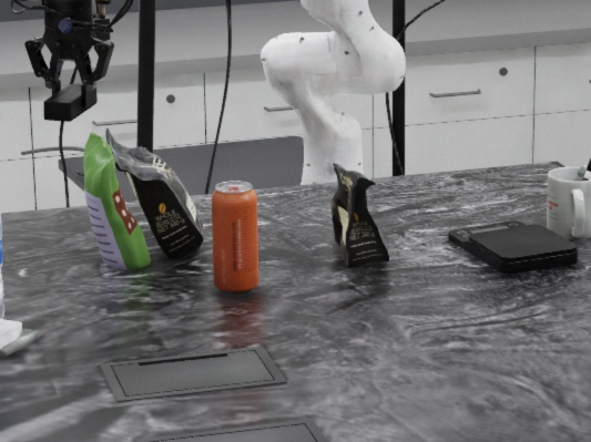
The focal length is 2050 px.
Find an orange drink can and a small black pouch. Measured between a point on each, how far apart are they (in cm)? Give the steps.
Orange drink can: at (235, 228), depth: about 294.9 cm
Small black pouch: at (346, 223), depth: about 312.0 cm
Gap in the image plane: about 16.9 cm
Depth gap = 312.0 - 294.9 = 17.1 cm
Straight-line distance = sqrt(gap in the image plane^2 + depth gap^2) = sqrt(16.9^2 + 17.1^2) = 24.0 cm
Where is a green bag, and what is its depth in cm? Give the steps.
Pixel: (128, 245)
Edges: (87, 140), (130, 269)
Size in pixels = sqrt((130 - 87)^2 + (269 - 140)^2) = 136 px
Real size: about 20.4 cm
Distance = focal length * real size / size in pixels = 2050 * 20.4 / 136 = 307.5 cm
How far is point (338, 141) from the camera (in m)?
3.630
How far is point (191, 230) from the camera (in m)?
3.119
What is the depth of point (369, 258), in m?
3.085
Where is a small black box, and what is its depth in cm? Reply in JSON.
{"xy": [58, 110], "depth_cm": 313.9}
